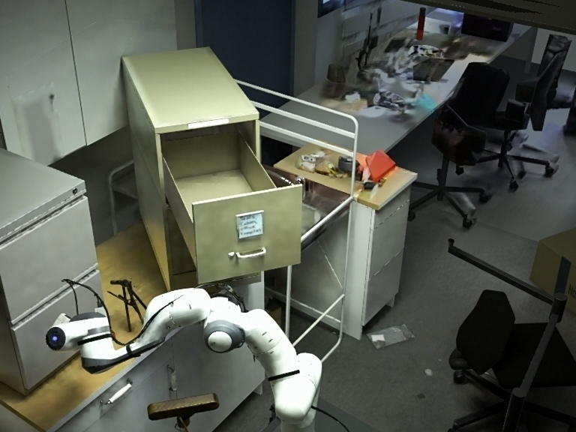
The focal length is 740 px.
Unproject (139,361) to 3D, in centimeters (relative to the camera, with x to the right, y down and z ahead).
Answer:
(-54.8, 53.4, 272.5)

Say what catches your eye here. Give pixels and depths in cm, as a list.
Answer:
- clear bag [382,338]: 412.9 cm
- chair [501,350]: 324.3 cm
- paper note [248,223]: 229.9 cm

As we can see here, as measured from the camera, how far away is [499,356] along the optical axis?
324.5 centimetres

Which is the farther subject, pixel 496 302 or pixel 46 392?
pixel 496 302

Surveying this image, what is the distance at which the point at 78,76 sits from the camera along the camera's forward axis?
2.950 metres

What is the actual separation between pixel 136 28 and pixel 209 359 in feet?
4.746

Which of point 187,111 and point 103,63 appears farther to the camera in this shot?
point 103,63

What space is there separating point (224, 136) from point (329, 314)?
5.410 ft

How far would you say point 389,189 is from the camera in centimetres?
374.2

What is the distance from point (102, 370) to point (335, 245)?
6.327 ft

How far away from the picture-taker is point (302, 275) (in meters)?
4.180

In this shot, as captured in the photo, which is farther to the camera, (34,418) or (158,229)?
(158,229)

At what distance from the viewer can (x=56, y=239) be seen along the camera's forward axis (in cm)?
240.6

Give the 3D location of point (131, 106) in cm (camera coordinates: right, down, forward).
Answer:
(-65.3, -45.5, 308.9)

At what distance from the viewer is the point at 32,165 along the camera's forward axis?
8.235 feet

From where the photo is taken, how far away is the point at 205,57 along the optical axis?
3.120 m

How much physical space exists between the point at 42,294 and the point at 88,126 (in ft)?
2.988

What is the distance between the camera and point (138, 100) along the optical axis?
2840 millimetres
